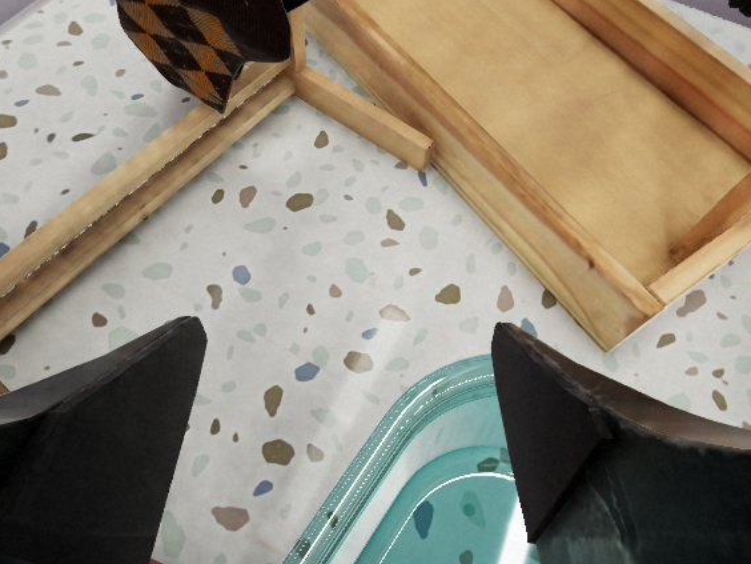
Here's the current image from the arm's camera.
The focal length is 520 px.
**Question:** What advance is still needed to bring the fingertips level with the surface at x=277, y=54?
A: 166 millimeters
B: 82 millimeters
**Answer:** A

**Question:** Am I, at my fingertips, closer than 200 millimeters to the wooden clothes rack at x=328, y=92?
A: Yes
B: No
**Answer:** B

**Question:** What left-right shift would put the TCP in line with the surface at x=265, y=127?
A: right 78 millimeters
B: left 78 millimeters
**Answer:** B

**Question:** Please report the distance between the fingertips and the surface at x=635, y=190.
A: 675 millimeters
B: 336 millimeters
**Answer:** B

**Question:** What's the camera depth reading for the surface at x=265, y=127?
A: 1301 millimeters
B: 2328 millimeters
C: 406 millimeters
D: 727 millimeters
**Answer:** C

